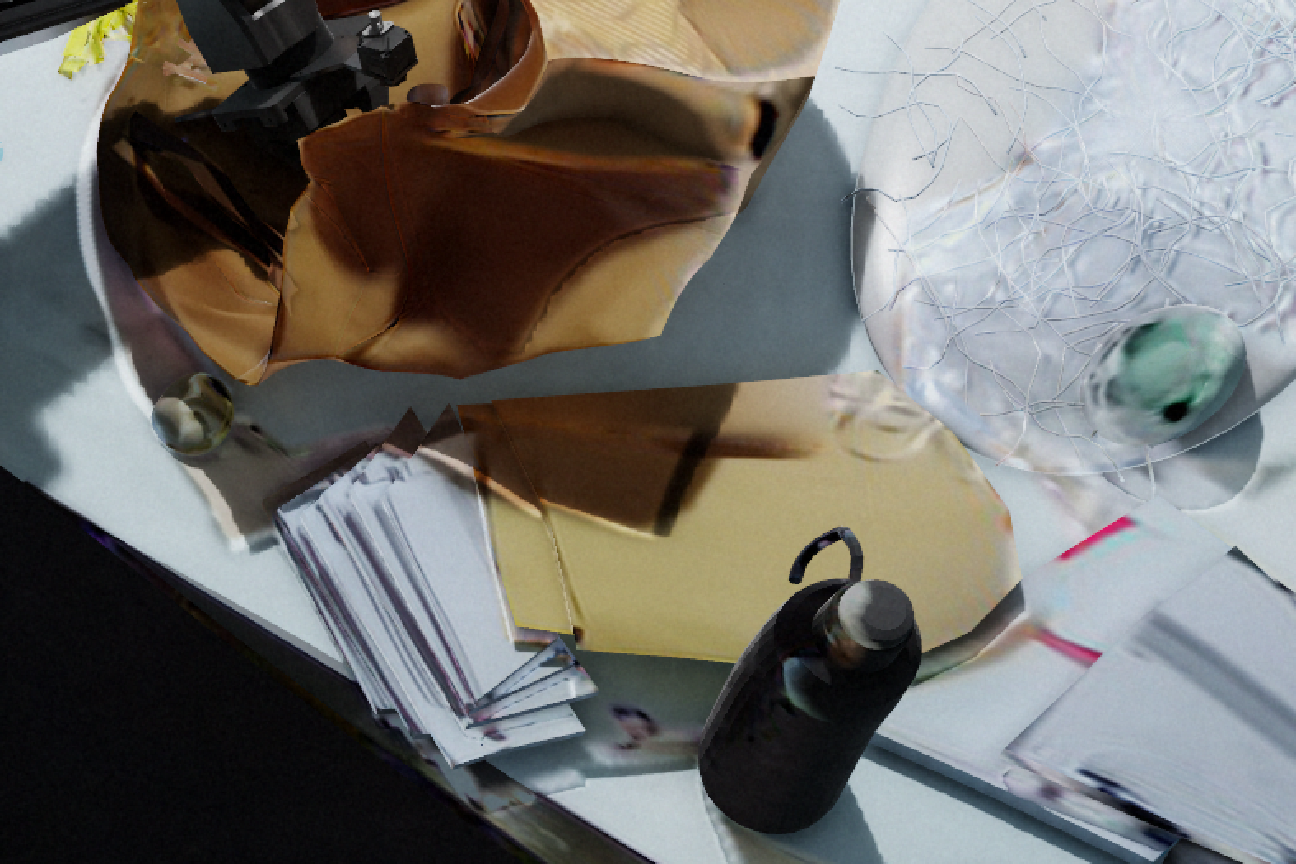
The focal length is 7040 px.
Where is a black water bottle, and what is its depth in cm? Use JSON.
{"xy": [807, 734], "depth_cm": 409.6}
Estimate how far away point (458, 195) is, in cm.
418.6
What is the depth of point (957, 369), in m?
4.378
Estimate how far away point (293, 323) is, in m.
4.149
